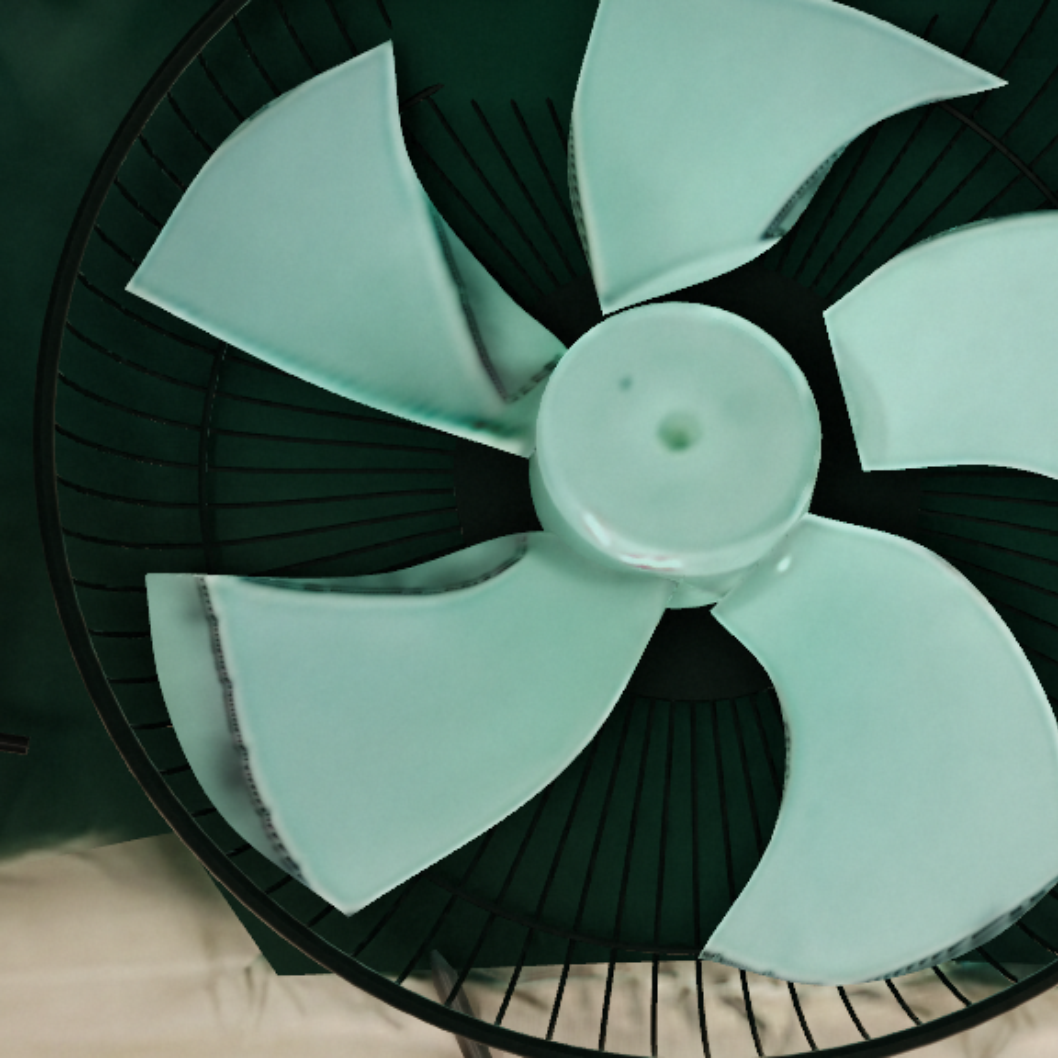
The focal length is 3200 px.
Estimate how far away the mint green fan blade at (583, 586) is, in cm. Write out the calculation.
Actual size ~ 16.1 cm
Edges: (334, 906), (776, 339)
Apparent size = sqrt((776 - 334)**2 + (906 - 339)**2) = 719 px
Distance = focal length * actual size / apparent size = 3200 * 16.1 / 719 = 71.7 cm
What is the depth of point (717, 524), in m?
0.71
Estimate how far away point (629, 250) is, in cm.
73.2
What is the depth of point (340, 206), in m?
0.74
